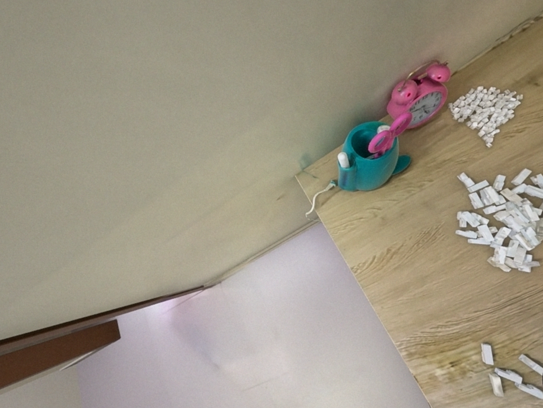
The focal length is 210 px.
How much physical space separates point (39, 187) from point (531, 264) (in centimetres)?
63.7

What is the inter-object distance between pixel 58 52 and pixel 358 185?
39.6 centimetres

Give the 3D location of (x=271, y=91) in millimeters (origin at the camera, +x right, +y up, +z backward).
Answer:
(1, 131, -245)

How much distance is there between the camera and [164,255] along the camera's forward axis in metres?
0.54

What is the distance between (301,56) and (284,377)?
53.96 inches

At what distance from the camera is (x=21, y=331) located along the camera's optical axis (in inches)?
21.70

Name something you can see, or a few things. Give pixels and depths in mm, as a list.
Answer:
- pink scissors (387, 135): 253 mm
- pink alarm clock (407, 95): 326 mm

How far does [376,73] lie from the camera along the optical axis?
0.30 m

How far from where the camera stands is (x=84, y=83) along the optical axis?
0.17m

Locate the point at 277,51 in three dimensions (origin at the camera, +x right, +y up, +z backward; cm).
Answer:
(0.7, 15.0, -20.7)

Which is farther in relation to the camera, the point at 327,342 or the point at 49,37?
the point at 327,342

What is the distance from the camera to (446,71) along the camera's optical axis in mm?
309

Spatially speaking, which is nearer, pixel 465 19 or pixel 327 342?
pixel 465 19

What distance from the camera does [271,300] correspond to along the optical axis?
3.841 ft

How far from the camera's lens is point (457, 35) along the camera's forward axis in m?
0.30

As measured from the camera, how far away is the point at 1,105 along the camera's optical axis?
0.16 metres

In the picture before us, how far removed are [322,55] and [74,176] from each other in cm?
29.9

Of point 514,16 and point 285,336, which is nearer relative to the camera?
point 514,16
